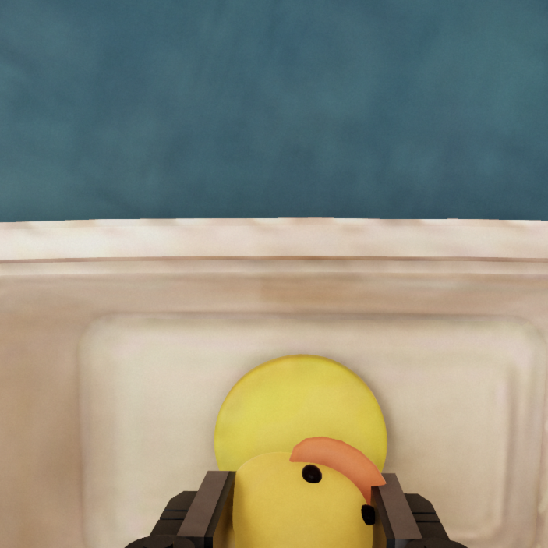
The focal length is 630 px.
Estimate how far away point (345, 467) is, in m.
0.138
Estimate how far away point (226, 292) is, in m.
0.153
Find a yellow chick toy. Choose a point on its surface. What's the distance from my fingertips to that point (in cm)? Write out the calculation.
Where the fingertips would meet: pixel (300, 522), depth ≈ 14.5 cm
Yellow chick toy: pixel (312, 512), depth ≈ 12.5 cm
Ahead = object depth − fingertip depth = 12.5 − 14.5 = -2.0 cm
Right of the fingertips ≈ 0.3 cm
Down from the fingertips ≈ -0.9 cm
Straight-line distance = √(ahead² + right² + down²) = √((-2.0)² + 0.3² + (-0.9)²) = 2.2 cm
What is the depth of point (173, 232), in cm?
12.5
